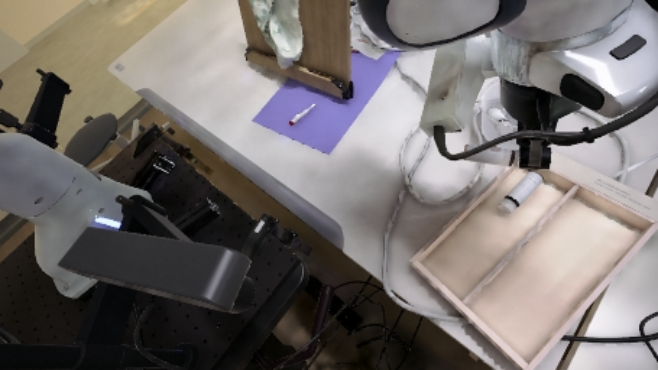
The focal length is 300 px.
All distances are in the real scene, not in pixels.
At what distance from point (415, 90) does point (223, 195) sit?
0.468 m

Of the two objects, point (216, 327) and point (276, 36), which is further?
point (276, 36)

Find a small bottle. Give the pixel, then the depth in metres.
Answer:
(517, 200), 0.443 metres

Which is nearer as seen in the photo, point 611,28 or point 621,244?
point 611,28

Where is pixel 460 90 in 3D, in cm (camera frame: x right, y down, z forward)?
(11.9, -8.6, 26.7)

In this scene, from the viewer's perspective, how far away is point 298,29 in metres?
0.680

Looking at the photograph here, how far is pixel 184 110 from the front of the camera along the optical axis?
88.8cm

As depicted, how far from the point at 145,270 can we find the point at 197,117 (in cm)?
71.8

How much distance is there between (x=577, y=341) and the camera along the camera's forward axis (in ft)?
1.233

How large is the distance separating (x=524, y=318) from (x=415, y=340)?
29.72 inches

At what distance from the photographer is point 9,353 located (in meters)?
0.281

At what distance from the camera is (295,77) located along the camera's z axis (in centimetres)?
76.1

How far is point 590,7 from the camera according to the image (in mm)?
185

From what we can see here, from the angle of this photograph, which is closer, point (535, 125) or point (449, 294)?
point (535, 125)

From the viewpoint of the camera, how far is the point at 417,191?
531 mm

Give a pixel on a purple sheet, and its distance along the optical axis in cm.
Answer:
[307,129], 69.0 cm

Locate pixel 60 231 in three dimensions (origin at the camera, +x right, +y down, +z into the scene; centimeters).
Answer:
(-43.7, 7.6, 50.0)

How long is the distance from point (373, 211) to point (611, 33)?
0.389 m

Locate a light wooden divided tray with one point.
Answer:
(563, 272)

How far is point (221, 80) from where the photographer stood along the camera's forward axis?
35.64 inches
